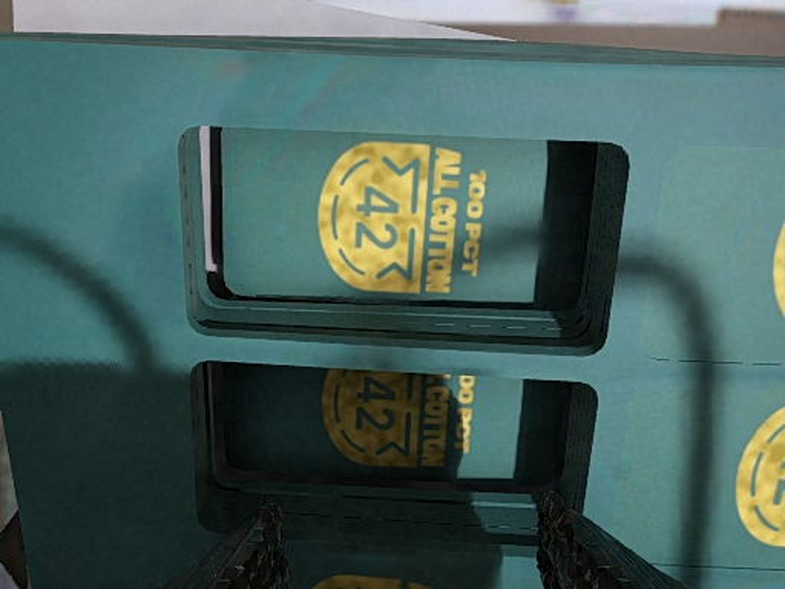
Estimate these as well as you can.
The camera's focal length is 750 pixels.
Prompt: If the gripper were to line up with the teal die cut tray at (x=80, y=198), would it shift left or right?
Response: Left.

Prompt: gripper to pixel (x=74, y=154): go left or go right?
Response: Left.

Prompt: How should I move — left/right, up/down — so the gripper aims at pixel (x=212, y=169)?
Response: Left: 1.9 in, up: 2.0 in.

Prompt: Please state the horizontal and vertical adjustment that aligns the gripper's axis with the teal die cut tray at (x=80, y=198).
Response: Left: 2.4 in, up: 2.2 in.

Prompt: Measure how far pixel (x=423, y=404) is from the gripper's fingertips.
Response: Approximately 1.7 in.

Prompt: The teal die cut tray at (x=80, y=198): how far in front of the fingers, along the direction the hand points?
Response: Approximately 0.9 in.

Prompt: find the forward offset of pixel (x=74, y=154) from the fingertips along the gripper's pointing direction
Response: Approximately 1.0 in.

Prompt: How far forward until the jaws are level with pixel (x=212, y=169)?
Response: Approximately 2.7 in.

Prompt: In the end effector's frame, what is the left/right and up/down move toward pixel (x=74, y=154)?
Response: Left: 2.4 in, up: 2.5 in.

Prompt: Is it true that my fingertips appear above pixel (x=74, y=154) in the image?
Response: No.

